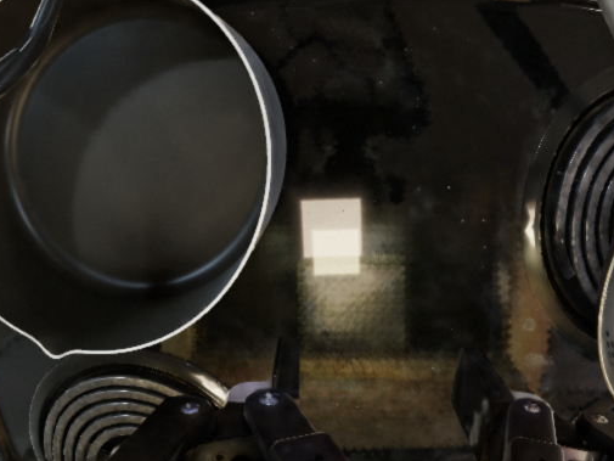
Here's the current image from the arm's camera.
measured distance the stove burner coil located at (567, 179) to the surface at (403, 129):
11.6 cm
the surface at (140, 298) to the surface at (15, 324) depth separation:
7.5 cm
the surface at (491, 139) distance from the surface at (366, 50):
10.0 cm
the stove burner coil located at (567, 179) depth from viewpoint:
31.0 cm
estimated depth of the surface at (403, 129):
32.5 cm
the surface at (366, 50) distance from viewpoint:
31.4 cm
the surface at (309, 229) distance from lens:
34.2 cm
viewer distance to the surface at (448, 130):
32.3 cm
